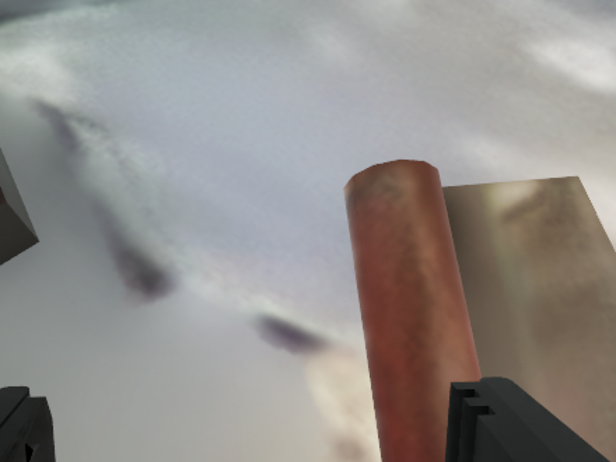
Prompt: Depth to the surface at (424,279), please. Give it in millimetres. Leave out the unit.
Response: 105

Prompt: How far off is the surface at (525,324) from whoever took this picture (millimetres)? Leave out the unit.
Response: 126

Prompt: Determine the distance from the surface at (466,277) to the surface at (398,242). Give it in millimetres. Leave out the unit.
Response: 29

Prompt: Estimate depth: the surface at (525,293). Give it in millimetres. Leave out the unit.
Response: 129

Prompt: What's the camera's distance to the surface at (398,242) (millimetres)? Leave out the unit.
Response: 109

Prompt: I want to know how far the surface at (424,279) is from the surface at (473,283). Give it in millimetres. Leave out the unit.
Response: 29

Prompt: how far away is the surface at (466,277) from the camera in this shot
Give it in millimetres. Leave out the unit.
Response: 130

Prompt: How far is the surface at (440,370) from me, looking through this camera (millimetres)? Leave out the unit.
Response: 98

